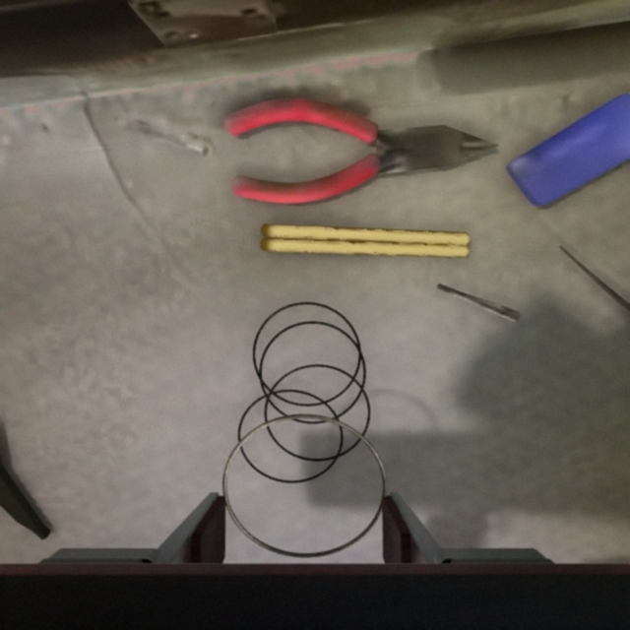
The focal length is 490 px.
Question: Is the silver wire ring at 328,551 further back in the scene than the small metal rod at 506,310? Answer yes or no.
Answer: no

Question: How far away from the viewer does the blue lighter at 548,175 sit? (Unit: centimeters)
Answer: Depth: 24.6 cm.

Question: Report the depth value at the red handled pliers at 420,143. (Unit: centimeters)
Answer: Roughly 24.7 cm.

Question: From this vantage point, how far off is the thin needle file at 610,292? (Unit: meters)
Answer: 0.264 m from the camera.

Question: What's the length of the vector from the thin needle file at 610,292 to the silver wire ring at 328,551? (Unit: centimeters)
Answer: Estimated: 19.9 cm.

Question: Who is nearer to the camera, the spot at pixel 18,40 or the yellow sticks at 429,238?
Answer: Looks like the spot at pixel 18,40.

